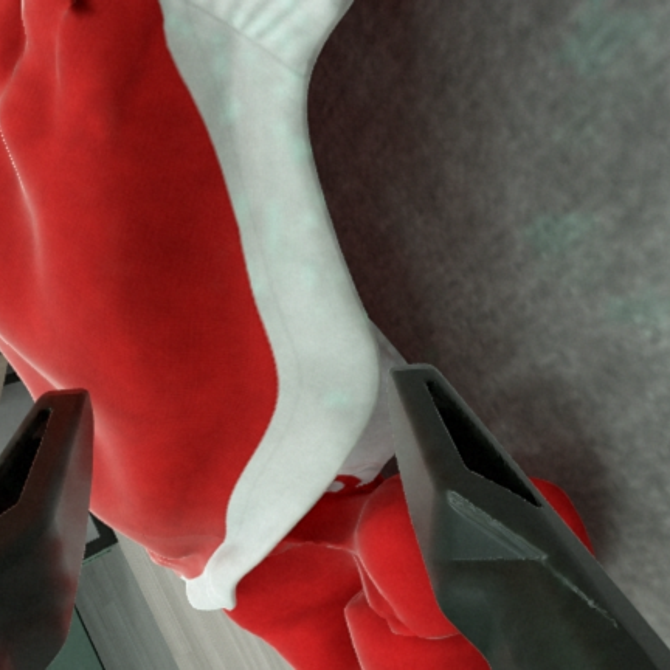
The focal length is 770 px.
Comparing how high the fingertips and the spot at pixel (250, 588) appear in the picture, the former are higher.
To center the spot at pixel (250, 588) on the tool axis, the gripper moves 0.002 m right and 0.112 m down.
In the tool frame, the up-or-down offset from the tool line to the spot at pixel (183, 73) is 0.038 m up.
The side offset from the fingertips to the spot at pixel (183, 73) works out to 0.006 m left.
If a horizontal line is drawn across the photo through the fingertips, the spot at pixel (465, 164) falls above it.
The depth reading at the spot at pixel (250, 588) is 0.218 m.
